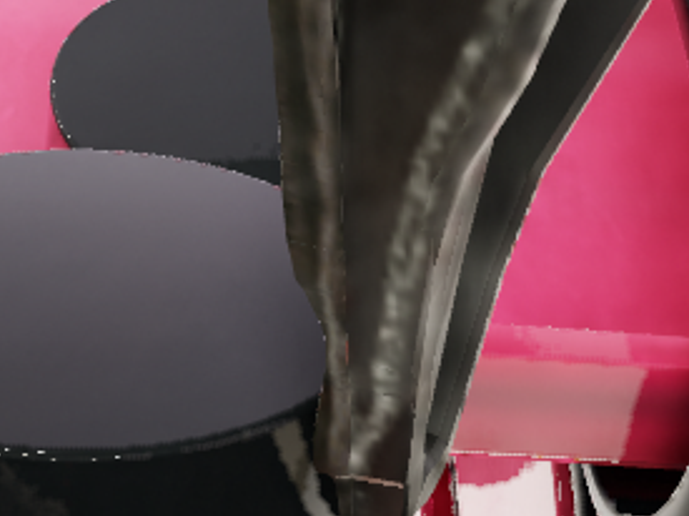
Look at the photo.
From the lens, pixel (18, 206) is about 141 mm away.
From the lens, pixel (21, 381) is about 119 mm away.
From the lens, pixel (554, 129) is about 129 mm away.
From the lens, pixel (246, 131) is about 242 mm away.
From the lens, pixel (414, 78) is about 92 mm away.
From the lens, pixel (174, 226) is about 140 mm away.
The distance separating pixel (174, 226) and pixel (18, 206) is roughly 12 mm.
